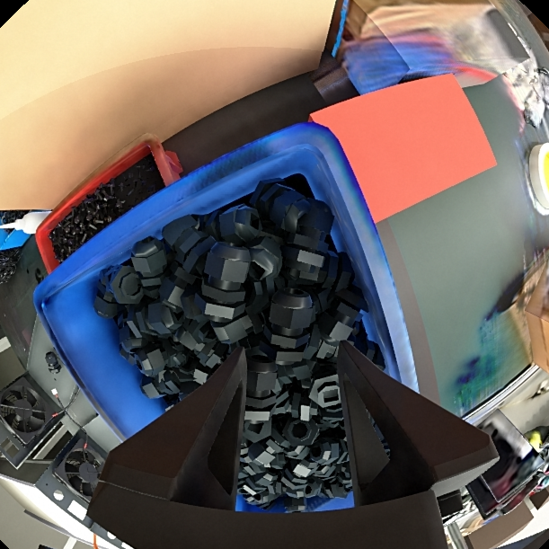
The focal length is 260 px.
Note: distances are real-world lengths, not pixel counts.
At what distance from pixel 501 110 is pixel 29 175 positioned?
1.707 ft

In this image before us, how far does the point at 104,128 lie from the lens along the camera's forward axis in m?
0.15

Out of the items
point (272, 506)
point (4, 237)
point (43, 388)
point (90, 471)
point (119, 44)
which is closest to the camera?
point (119, 44)

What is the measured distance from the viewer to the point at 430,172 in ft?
0.47

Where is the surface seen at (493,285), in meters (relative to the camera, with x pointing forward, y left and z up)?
(0.252, -0.286, -0.011)

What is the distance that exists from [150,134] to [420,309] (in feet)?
1.07

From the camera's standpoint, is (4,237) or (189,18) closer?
(189,18)

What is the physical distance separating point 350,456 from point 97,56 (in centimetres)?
22.4

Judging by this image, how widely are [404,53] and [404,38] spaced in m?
0.02

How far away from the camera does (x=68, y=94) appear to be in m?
0.09

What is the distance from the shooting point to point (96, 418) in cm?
31.3

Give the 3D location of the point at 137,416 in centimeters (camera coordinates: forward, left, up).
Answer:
(13.8, 9.2, -9.4)

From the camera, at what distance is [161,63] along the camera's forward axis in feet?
0.38

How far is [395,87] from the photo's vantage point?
131 millimetres

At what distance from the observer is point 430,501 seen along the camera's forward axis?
2.8cm

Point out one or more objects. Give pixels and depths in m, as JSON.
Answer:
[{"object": "black cable gland", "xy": [296, 309], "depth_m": 0.106}]

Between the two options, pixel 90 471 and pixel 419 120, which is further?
pixel 90 471

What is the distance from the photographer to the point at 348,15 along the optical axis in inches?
5.29
